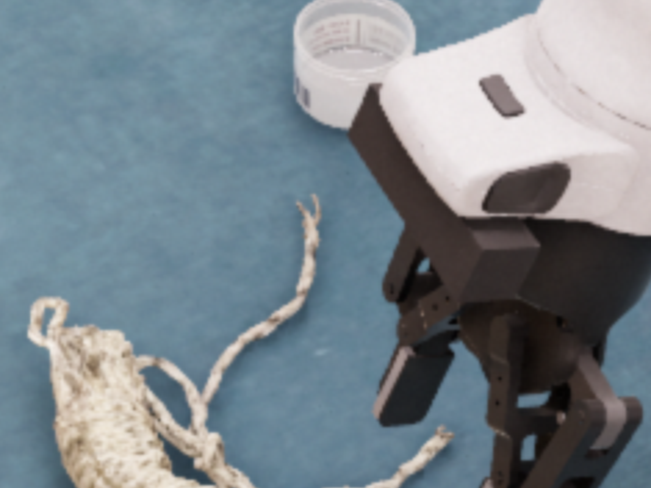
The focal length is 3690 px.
Which is the more distant of the point at [416, 187] and the point at [225, 314]?
point at [225, 314]
What distance separates the point at [475, 148] from the coiled rope near [95, 384] (m)? No need to be exact.
0.3
I'd like the distance from the camera to the coiled rope near [95, 384]. Answer in m. No need to be exact.
1.6
